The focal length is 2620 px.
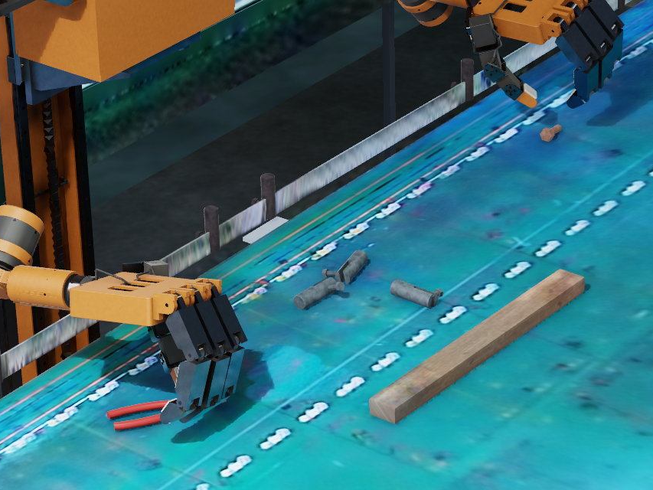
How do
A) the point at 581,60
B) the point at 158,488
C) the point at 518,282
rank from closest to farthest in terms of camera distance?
the point at 158,488
the point at 518,282
the point at 581,60

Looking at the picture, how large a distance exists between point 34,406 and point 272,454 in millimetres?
330

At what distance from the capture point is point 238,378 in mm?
3391

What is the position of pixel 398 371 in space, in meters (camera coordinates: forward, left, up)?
(3.396, -0.093, -0.164)

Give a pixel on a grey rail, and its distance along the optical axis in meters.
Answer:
[285,197], 3.853 meters

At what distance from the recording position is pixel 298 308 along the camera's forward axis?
3548mm

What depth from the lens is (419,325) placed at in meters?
3.499

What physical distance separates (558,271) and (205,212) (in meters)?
0.514

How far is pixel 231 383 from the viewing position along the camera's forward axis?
10.711ft

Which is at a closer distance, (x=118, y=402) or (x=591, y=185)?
(x=118, y=402)

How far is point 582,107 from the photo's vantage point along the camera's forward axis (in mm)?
4086

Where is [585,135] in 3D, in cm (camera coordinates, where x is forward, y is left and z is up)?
(400.0, -39.5, 16.8)

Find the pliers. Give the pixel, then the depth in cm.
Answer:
(128,409), 331.1 cm

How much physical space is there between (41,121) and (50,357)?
406 mm

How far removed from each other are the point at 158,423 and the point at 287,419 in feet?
0.531

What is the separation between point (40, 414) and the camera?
3325 mm

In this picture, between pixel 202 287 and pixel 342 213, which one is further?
pixel 342 213

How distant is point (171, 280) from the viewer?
3.287m

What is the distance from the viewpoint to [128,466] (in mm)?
3213

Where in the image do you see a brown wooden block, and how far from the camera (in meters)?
(472,349), 3.393 meters

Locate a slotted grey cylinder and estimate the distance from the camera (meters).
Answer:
(353, 269), 3.608 meters
